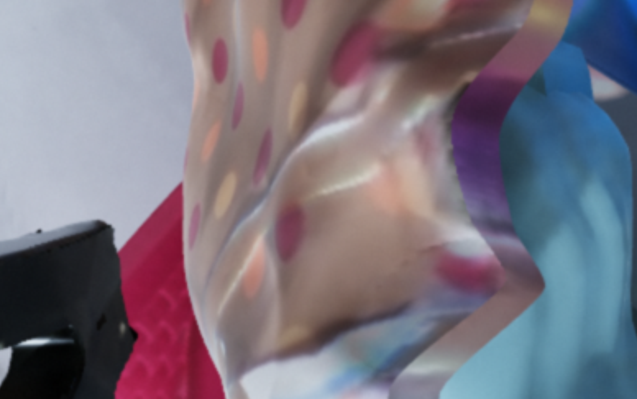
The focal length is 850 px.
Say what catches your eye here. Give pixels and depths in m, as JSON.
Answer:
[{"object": "brown polka dot cloth", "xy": [426, 56], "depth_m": 0.129}]

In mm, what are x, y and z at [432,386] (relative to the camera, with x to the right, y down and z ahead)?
(18, 29, 130)

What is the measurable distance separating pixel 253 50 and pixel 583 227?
0.076 m

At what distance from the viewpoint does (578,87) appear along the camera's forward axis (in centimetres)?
17.8

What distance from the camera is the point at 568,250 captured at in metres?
0.158

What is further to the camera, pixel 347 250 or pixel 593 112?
pixel 593 112

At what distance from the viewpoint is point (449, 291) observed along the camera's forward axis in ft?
0.438

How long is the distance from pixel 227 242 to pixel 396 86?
60mm

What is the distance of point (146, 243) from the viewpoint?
33.8 cm

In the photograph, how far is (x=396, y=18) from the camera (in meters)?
0.133

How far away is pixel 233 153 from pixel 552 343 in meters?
0.078

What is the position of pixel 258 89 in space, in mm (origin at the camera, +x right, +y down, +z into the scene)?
(-12, -22, 175)

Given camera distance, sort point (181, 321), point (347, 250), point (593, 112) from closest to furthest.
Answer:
point (347, 250) → point (593, 112) → point (181, 321)

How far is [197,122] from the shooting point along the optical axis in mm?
224

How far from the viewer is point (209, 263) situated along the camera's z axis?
0.596 feet

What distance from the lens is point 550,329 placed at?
0.159 meters
